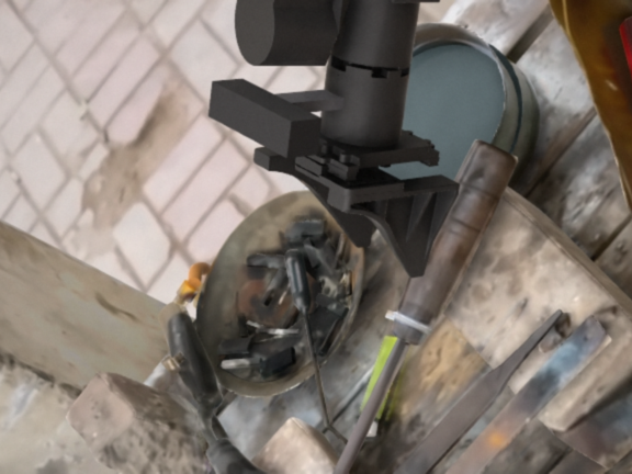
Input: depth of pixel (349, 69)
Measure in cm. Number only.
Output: 131
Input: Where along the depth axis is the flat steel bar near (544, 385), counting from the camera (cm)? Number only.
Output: 136
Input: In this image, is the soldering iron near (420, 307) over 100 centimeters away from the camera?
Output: Yes.
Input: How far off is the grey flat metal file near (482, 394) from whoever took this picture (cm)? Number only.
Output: 139
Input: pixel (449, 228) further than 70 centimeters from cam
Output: Yes.
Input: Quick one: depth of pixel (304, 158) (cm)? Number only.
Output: 132
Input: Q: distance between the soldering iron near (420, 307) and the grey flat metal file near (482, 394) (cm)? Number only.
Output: 8
